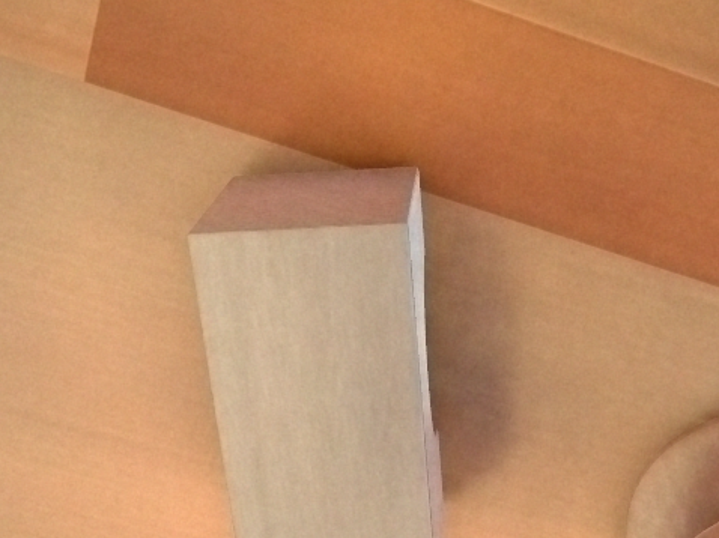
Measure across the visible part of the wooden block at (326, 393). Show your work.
Actual span ≈ 2.9 cm
Endpoints: (213, 402), (428, 386)
Span in pixels = sqrt((428 - 213)^2 + (402 - 386)^2) = 216 px
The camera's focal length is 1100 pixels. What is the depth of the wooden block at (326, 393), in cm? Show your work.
Depth = focal length * actual span / span in pixels = 1100 * 2.9 / 216 = 14.8 cm
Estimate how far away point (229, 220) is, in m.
0.146
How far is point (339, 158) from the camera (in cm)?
16.8
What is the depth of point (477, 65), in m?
0.163
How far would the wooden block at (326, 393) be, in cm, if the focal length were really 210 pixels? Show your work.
Depth = focal length * actual span / span in pixels = 210 * 2.9 / 216 = 2.8 cm
